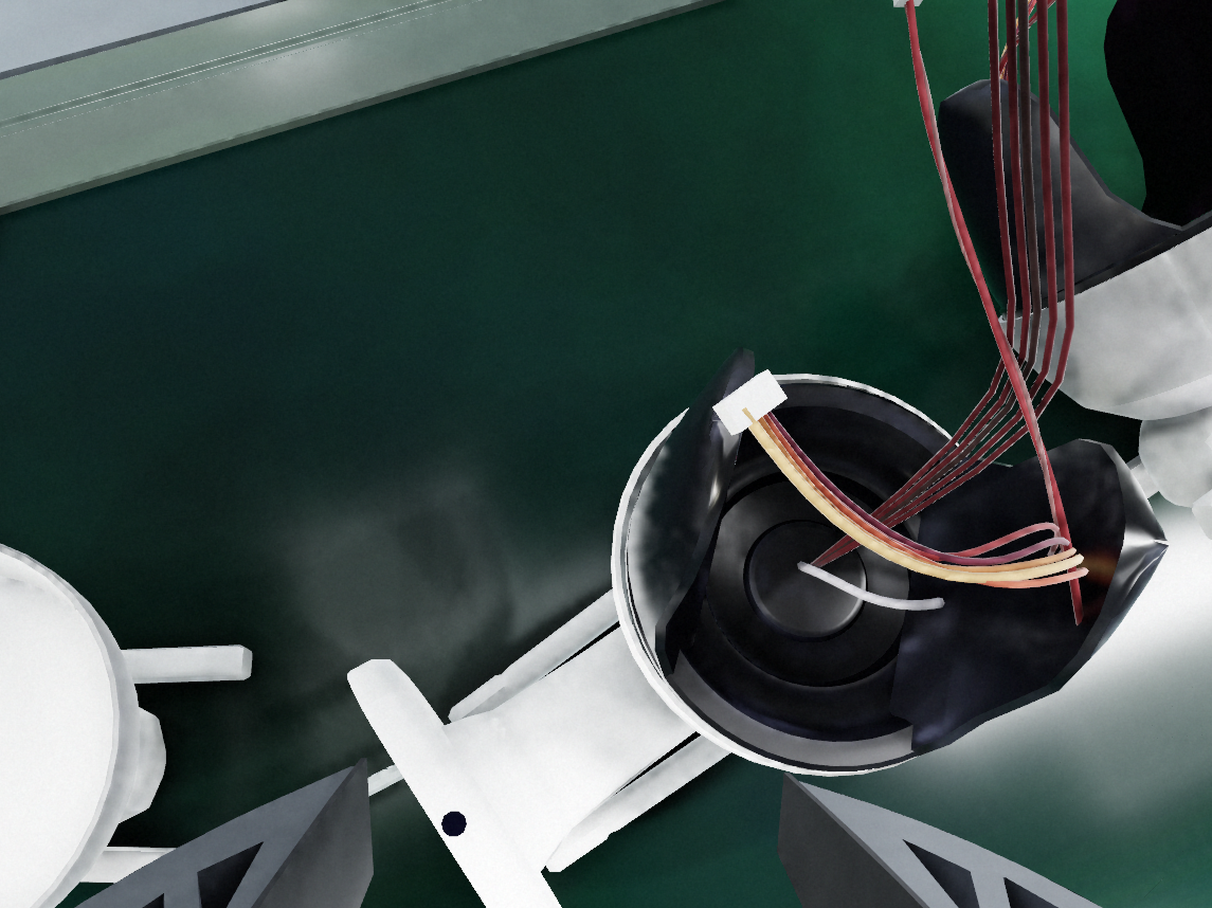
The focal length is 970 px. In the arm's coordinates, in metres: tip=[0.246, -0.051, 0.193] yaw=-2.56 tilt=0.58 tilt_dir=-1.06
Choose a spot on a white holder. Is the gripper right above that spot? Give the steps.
White holder: pixel (597, 734)
Spot straight below the gripper: (545, 800)
Offset right in the image: about 0.012 m
Offset up in the image: about 0.015 m
Image right, in the arm's axes = (cos(yaw), sin(yaw)) = (cos(-2.56), sin(-2.56)) = (-0.836, -0.549)
Image up, in the arm's axes = (-sin(yaw), cos(yaw)) = (0.549, -0.836)
Move = offset right * image right + offset up * image up = 0.012 * (-0.836, -0.549) + 0.015 * (0.549, -0.836) = (-0.002, -0.019) m
Target = tip + move = (0.246, -0.051) + (-0.002, -0.019) = (0.244, -0.070) m
Length of the move = sqrt((-0.002)^2 + (-0.019)^2) = 0.019 m
Lined up (within 0.02 m)? 0.019 < 0.02, so yes
